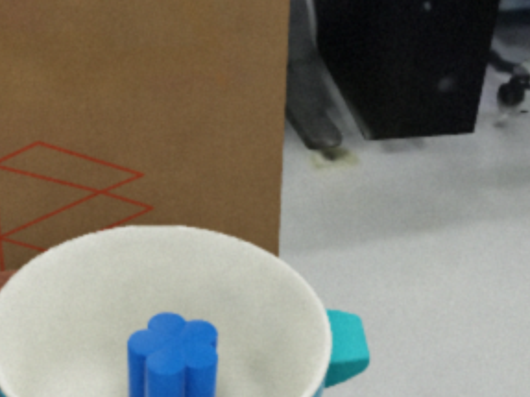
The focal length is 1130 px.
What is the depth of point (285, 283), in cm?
46.7
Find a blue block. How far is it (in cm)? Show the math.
Location: (174, 366)
Edge pixels: (127, 372), (217, 372)
Size in the image = 217 - 127 = 90 px
Real size ≈ 3.8 cm
Depth = focal length · real size / size in the image = 1130 · 3.8 / 90 = 47.7 cm
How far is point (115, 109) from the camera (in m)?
0.512
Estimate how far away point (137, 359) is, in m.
0.458
